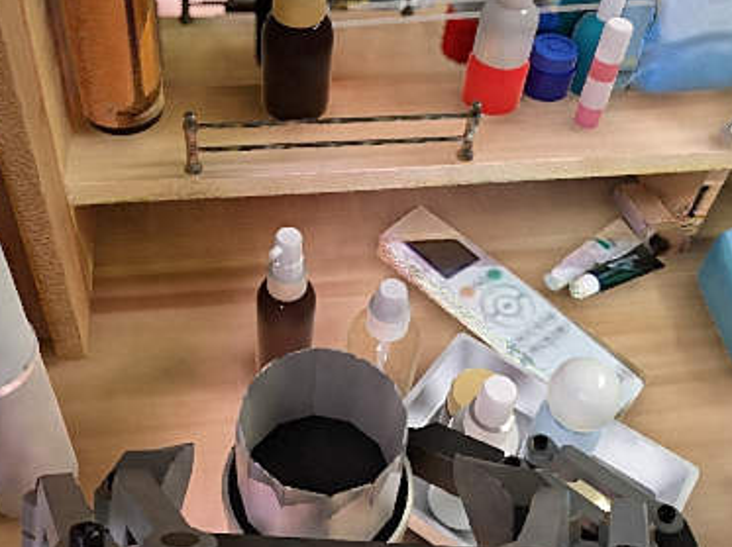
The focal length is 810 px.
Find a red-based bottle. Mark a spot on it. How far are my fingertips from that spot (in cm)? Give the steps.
Where the fingertips would meet: at (323, 456), depth ≈ 23.0 cm
Red-based bottle: at (495, 36), depth ≈ 48.6 cm
Ahead = object depth − fingertip depth = 48.6 − 23.0 = 25.6 cm
Right of the fingertips ≈ 10.5 cm
Down from the fingertips ≈ -17.9 cm
Straight-line distance = √(ahead² + right² + down²) = √(25.6² + 10.5² + (-17.9)²) = 33.0 cm
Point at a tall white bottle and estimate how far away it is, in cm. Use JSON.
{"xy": [26, 442], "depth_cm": 37.8}
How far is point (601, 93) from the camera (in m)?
0.50
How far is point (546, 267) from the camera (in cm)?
57.0
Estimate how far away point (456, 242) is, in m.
0.56
